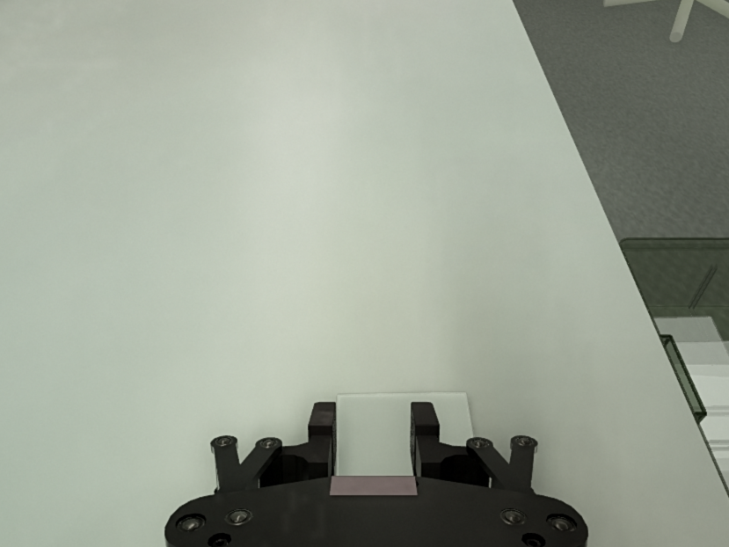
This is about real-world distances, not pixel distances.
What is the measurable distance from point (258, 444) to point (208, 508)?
36 mm

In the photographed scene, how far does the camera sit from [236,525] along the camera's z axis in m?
0.12

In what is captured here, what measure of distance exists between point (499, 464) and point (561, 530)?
0.03 meters

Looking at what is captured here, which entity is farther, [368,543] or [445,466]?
[445,466]

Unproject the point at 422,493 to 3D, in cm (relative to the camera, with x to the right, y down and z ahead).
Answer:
(1.4, 5.1, 13.2)

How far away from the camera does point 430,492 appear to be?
5.20 inches

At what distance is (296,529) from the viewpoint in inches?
4.68

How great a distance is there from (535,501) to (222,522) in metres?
0.07

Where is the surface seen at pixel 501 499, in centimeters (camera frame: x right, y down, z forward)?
(3.1, 5.2, 12.9)

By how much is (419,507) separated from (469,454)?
0.04 metres

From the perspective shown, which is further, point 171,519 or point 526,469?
point 526,469

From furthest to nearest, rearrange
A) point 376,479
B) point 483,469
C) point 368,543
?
point 483,469, point 376,479, point 368,543

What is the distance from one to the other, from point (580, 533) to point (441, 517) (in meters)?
0.03

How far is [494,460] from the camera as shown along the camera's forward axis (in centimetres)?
15.3

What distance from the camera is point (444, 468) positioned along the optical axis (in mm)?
162

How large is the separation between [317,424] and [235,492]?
0.04 m

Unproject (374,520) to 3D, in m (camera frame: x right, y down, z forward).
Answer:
(0.002, 0.054, 0.122)

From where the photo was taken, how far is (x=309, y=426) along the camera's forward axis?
0.570 feet

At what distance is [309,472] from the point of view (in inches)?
6.28

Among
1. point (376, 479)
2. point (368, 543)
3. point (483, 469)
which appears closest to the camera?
point (368, 543)

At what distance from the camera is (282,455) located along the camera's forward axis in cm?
16.3

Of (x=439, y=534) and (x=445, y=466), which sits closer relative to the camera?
(x=439, y=534)

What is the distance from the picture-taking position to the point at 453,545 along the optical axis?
11.4 cm
